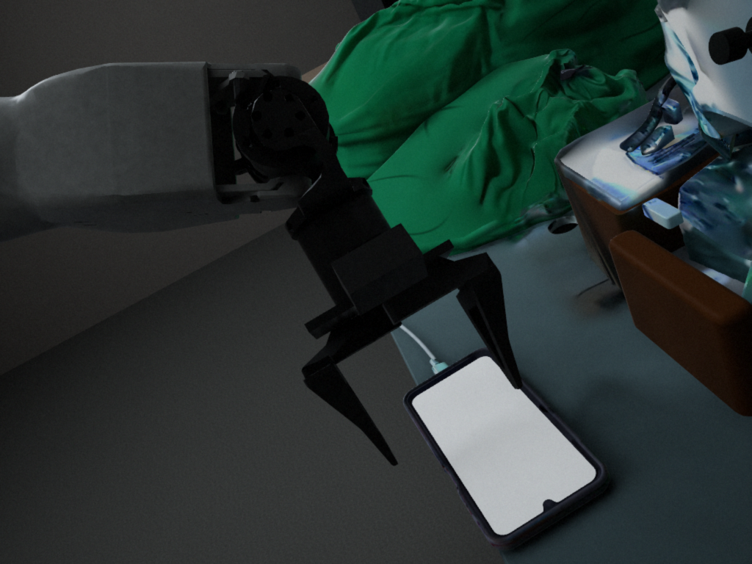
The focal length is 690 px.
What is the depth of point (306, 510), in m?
1.57
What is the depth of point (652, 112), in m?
0.48
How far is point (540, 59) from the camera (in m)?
0.73
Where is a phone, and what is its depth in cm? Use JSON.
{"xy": [530, 457], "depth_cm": 41.7}
